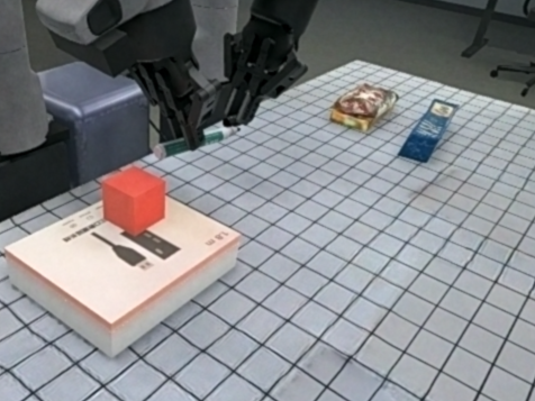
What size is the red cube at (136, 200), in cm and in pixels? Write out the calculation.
True size ~ 6.9 cm
Endpoints: (102, 200), (165, 200)
Apparent size = 165 - 102 = 63 px
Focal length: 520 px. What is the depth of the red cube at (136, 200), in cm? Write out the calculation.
Depth = focal length * true size / apparent size = 520 * 6.9 / 63 = 57.0 cm
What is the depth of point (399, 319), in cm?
56.9
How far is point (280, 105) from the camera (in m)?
1.043
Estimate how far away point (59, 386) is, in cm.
46.4
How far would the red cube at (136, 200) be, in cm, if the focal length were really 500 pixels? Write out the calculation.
Depth = focal length * true size / apparent size = 500 * 6.9 / 63 = 54.8 cm
